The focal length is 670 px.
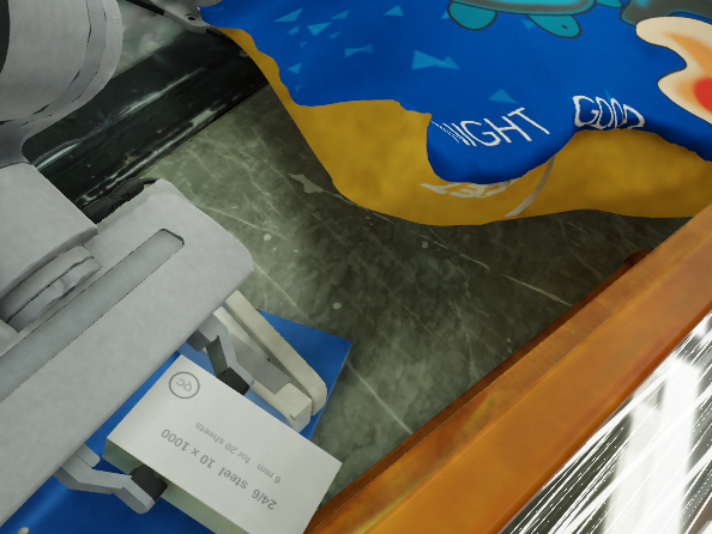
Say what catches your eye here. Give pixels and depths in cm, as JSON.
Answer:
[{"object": "printed pillow", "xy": [384, 76], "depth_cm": 47.5}, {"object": "small white box", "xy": [247, 473], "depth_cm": 36.6}]

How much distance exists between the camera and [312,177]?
0.66 metres

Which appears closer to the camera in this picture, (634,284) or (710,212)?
(634,284)

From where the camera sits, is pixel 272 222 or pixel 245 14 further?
pixel 245 14

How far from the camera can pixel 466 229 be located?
63.9 cm

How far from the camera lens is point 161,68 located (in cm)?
74.5

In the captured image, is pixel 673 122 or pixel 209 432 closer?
pixel 209 432

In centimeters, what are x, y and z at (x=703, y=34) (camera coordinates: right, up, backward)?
(31.1, 20.9, -56.0)

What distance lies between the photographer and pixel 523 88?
1.491 ft

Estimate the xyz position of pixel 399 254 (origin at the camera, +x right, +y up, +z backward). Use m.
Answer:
(0.041, 0.012, -0.605)

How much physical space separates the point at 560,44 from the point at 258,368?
328 mm

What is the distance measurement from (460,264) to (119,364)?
33.6cm

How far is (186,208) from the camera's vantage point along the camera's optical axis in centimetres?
40.8

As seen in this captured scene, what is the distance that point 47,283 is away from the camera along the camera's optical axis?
0.34m

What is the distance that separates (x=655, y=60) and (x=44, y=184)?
18.08 inches

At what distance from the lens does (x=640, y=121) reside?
1.521 ft

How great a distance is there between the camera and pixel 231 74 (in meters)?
0.76

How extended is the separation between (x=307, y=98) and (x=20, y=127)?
0.19 m
